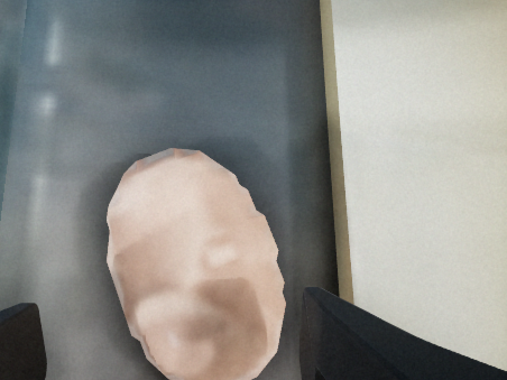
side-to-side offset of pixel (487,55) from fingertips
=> right by 71 millimeters
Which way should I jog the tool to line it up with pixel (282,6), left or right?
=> right
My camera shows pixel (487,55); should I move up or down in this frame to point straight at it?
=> up
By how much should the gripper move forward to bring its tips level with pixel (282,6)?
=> about 75 millimeters
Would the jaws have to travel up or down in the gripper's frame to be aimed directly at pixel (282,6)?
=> up
